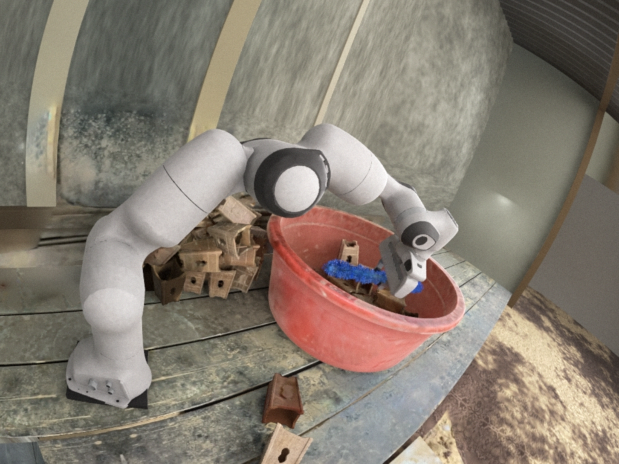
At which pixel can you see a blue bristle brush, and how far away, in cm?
(358, 273), 81.3 cm

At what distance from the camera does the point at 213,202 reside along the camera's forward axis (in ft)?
1.329

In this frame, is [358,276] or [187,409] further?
[358,276]

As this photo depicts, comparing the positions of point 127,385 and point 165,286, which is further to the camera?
point 165,286

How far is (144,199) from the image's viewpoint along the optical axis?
0.360m

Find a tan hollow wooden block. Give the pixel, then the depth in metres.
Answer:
(295, 447), 0.487 metres

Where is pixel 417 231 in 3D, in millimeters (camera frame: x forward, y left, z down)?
(632, -250, -2)

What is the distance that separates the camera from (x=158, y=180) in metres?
0.364

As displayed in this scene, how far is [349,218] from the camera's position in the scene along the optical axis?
1.302 metres

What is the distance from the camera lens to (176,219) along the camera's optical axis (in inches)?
14.86

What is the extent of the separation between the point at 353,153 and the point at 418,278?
1.351 ft

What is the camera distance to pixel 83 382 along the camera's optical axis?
0.436 m

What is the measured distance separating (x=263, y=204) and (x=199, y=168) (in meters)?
0.104

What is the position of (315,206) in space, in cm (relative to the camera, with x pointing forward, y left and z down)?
(121.9, -2.5, -10.7)

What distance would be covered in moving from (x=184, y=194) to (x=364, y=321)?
539 mm

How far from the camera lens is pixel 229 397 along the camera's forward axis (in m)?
0.628

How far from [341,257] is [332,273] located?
1.603 ft

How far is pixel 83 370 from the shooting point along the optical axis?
42.6 centimetres

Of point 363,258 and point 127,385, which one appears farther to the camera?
point 363,258
